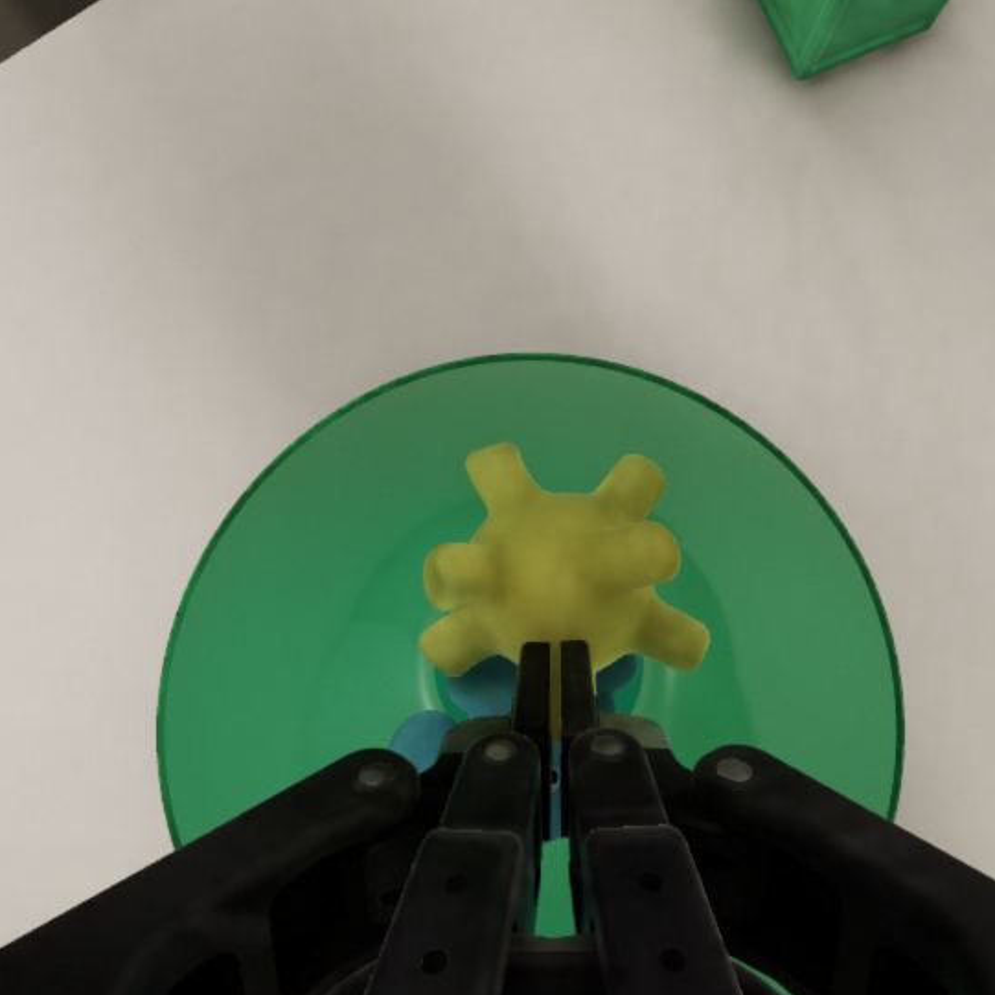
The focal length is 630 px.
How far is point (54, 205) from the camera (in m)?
0.223
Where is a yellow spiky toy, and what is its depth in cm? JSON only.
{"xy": [594, 537], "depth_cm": 14.1}
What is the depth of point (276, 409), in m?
0.217
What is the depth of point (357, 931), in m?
0.092
